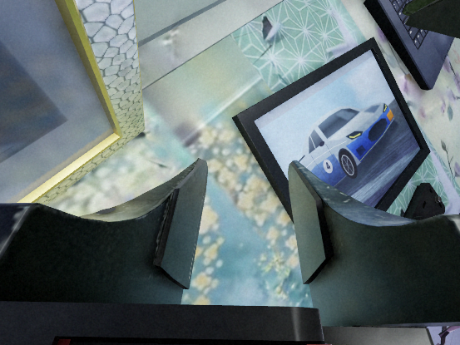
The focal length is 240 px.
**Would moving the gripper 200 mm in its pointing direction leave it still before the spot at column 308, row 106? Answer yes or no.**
No

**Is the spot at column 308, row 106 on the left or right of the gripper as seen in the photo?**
Right

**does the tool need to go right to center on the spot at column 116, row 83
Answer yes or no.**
No

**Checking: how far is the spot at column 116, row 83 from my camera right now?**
135 mm

